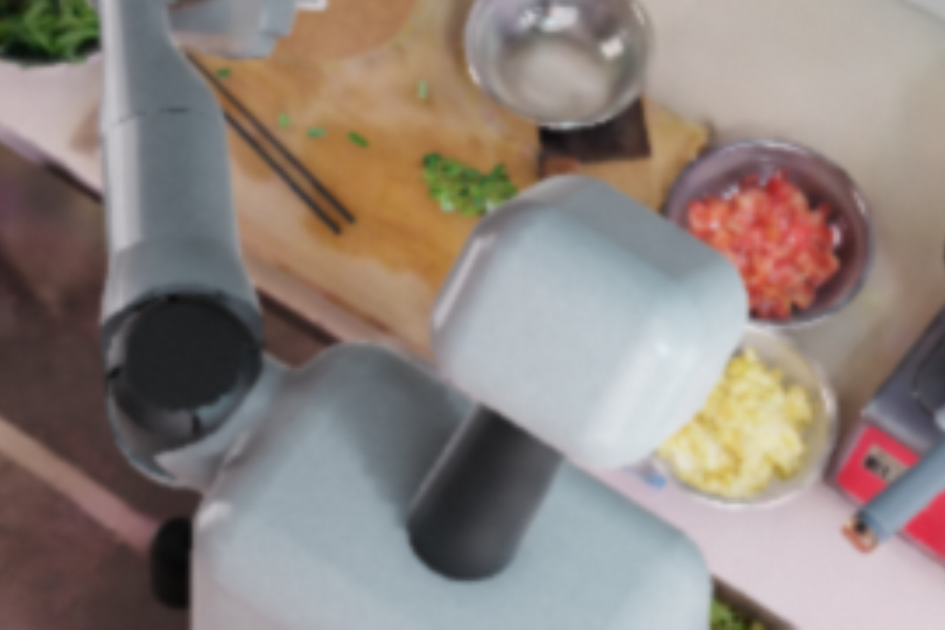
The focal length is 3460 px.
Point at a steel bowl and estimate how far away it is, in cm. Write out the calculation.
Location: (526, 19)
Edges: (465, 43), (658, 43)
Size in pixels = 658 − 465 = 193 px
True size ≈ 16.7 cm
Depth = focal length × true size ÷ size in pixels = 3460 × 16.7 ÷ 193 = 299.4 cm
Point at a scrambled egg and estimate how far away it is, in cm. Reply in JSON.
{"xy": [750, 474], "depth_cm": 284.7}
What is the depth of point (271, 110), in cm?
300.7
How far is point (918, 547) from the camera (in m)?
2.825
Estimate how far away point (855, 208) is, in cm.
297.2
